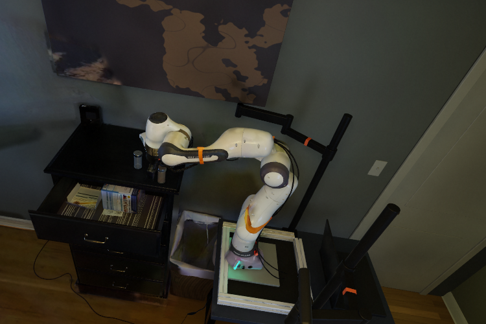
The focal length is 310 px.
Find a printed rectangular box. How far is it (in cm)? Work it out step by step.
Position in the image: (109, 192)
Endpoints: (101, 195), (141, 202)
Size in pixels = √((141 − 101)² + (202 − 195)²) = 41 px
True size ≈ 20.8 cm
Depth = focal length × true size / size in pixels = 310 × 20.8 / 41 = 157.3 cm
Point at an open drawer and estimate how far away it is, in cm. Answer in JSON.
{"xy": [144, 227], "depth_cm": 159.8}
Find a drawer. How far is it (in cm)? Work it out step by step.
Position in the image: (116, 280)
Endpoints: (78, 275), (162, 288)
Size in pixels = √((162 − 78)² + (288 − 275)²) = 85 px
True size ≈ 59.4 cm
Depth = focal length × true size / size in pixels = 310 × 59.4 / 85 = 216.6 cm
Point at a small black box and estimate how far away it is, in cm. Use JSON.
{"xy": [87, 113], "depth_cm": 180.7}
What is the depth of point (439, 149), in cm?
178.1
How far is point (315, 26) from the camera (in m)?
1.44
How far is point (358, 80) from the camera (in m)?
1.58
